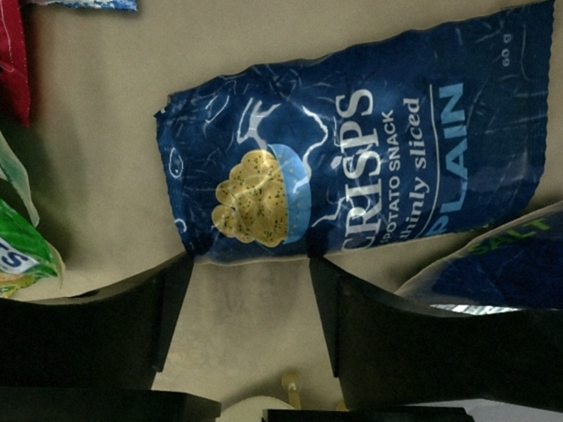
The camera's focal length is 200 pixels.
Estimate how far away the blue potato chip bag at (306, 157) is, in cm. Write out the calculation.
True size ≈ 20.1 cm
Edge pixels: (167, 187), (548, 106)
Size in pixels = √((548 − 167)² + (187 − 106)²) = 390 px
Depth = focal length × true size ÷ size in pixels = 200 × 20.1 ÷ 390 = 10.3 cm
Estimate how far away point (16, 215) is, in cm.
11.6
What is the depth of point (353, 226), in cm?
10.9
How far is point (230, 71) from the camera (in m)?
0.107
